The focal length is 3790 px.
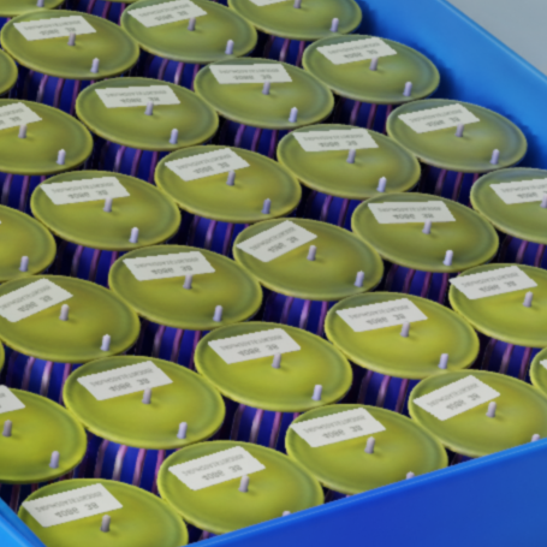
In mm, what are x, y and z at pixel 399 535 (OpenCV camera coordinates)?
(27, 56, 810)

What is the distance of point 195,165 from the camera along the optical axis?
3.034 ft

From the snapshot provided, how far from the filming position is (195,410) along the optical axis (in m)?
0.83

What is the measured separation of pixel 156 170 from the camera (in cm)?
92.0

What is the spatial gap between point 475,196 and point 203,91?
0.08m

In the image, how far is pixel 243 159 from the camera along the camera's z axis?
93.1 cm

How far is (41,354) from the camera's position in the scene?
2.759ft

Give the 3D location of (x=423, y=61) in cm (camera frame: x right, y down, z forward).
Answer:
(3.9, -5.5, 99.1)

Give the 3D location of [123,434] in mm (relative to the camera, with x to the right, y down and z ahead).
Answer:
(-32, 35, 818)

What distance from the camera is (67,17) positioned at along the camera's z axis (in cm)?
98.1

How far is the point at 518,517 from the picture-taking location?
0.83 m

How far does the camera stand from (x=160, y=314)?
2.832ft

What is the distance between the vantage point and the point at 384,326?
34.39 inches
